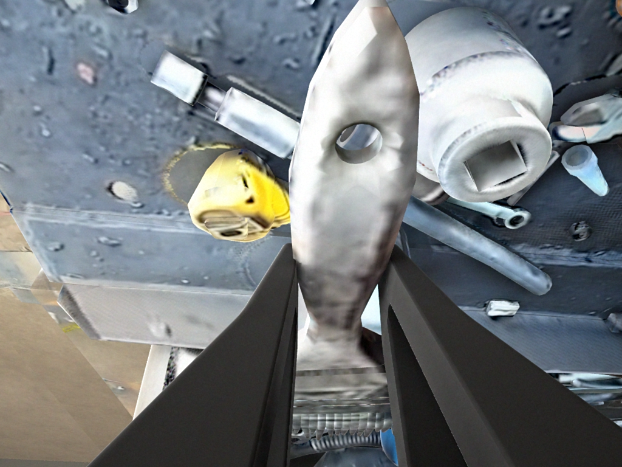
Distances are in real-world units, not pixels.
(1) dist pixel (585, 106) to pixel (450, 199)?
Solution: The vector from pixel (585, 106) to pixel (450, 199) has a length of 3.4 in.
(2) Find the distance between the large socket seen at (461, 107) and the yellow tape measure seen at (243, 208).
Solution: Measured in 3D, the distance from the large socket seen at (461, 107) to the yellow tape measure seen at (243, 208) is 4.9 in.
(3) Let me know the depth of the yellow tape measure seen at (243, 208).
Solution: From where the picture was taken, the yellow tape measure seen at (243, 208) is about 9.3 in away.
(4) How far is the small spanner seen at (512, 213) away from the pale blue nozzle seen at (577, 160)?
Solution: Going straight from the small spanner seen at (512, 213) to the pale blue nozzle seen at (577, 160) covers 2.0 in.
